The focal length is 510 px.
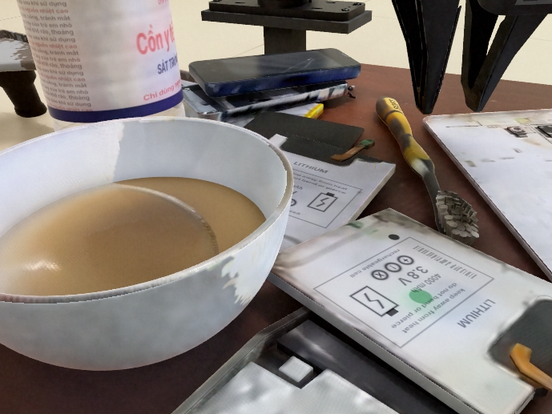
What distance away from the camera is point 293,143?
28.6 cm

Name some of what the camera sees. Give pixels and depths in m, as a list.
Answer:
- white battery (397, 263): 0.185 m
- black phone (228, 74): 0.354 m
- white bowl (86, 275): 0.159 m

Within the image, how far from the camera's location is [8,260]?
0.167m

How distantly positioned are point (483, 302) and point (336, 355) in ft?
0.174

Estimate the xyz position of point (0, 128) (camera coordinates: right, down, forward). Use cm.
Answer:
(-35.7, -10.2, 65.9)

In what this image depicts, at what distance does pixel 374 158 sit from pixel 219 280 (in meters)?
0.162

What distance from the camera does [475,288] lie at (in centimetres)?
17.2

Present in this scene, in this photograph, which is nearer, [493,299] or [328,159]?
[493,299]

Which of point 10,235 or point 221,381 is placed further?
point 10,235

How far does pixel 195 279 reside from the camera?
121 mm

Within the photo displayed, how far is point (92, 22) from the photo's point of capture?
0.216 m

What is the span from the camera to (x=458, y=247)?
0.196m

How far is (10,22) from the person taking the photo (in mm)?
1136

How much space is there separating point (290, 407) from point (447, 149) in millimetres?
198

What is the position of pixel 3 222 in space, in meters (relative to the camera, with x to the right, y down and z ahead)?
(-0.097, 0.005, 0.180)

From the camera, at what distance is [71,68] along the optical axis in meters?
0.225

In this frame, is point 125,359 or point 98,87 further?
point 98,87

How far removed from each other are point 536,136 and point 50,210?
0.897 feet
